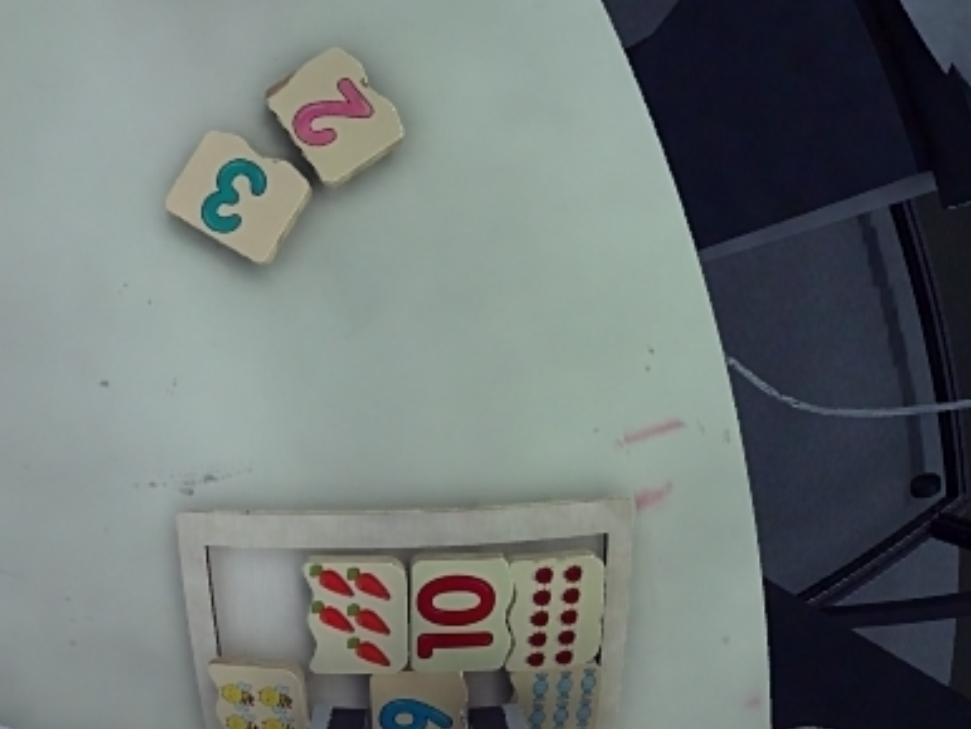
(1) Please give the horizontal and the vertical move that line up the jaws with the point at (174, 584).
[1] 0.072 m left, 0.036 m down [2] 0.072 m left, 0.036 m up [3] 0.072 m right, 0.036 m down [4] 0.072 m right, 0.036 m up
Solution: [2] 0.072 m left, 0.036 m up
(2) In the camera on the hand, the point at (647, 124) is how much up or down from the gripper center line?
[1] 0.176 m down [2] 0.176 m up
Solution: [2] 0.176 m up
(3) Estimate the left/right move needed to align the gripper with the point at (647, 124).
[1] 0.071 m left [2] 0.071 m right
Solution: [2] 0.071 m right
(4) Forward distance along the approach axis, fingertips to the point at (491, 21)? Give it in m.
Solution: 0.012 m
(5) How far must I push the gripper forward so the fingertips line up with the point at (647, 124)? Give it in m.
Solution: 0.012 m
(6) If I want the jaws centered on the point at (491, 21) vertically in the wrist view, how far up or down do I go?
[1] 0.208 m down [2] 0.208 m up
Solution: [2] 0.208 m up
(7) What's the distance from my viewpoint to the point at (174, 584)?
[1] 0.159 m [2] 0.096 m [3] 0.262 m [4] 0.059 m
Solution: [1] 0.159 m
